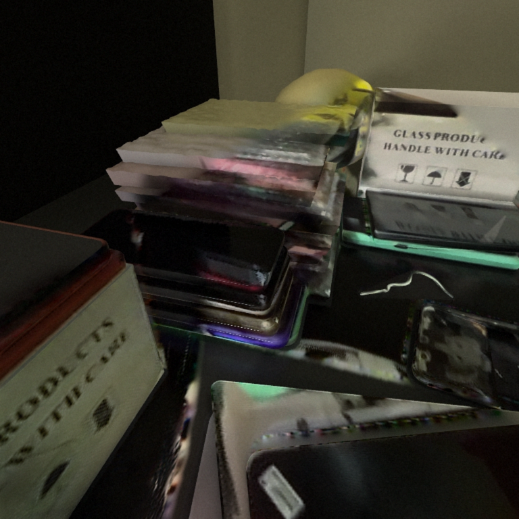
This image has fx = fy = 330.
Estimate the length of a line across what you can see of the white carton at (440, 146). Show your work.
True size ≈ 12.7 cm
Opposite edges: (439, 194), (443, 90)
Size in pixels = sqrt((443 - 439)^2 + (194 - 90)^2) = 104 px
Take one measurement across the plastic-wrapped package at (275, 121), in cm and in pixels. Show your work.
True size ≈ 18.9 cm
Opposite edges: (173, 116), (351, 126)
Size in pixels = sqrt((351 - 173)^2 + (126 - 116)^2) = 178 px
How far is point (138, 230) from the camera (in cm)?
25.5
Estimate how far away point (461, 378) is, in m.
0.206
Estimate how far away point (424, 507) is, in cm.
13.5
